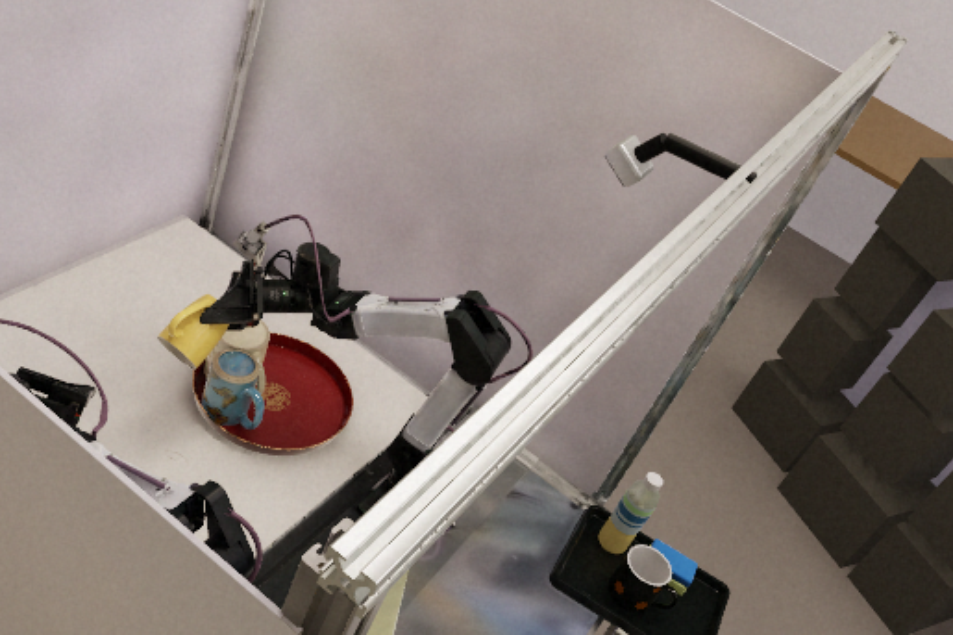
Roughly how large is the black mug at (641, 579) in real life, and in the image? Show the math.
Real size ≈ 11.0 cm
Opposite edges: (637, 546), (646, 610)
Size in pixels = sqrt((646 - 637)^2 + (610 - 546)^2) = 65 px
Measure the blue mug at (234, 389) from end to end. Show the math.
Real size ≈ 13.7 cm
Opposite edges: (229, 425), (241, 349)
Size in pixels = sqrt((241 - 229)^2 + (425 - 349)^2) = 77 px
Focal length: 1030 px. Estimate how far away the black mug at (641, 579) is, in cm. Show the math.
Depth = focal length * real size / size in pixels = 1030 * 11.0 / 65 = 174.3 cm
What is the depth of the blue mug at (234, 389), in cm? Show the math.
Depth = focal length * real size / size in pixels = 1030 * 13.7 / 77 = 183.3 cm
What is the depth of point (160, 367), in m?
1.908
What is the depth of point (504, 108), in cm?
180.4
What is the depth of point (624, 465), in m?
1.975
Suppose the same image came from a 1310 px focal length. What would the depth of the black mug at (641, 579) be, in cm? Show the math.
Depth = focal length * real size / size in pixels = 1310 * 11.0 / 65 = 221.7 cm
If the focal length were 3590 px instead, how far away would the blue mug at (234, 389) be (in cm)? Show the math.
Depth = focal length * real size / size in pixels = 3590 * 13.7 / 77 = 638.7 cm
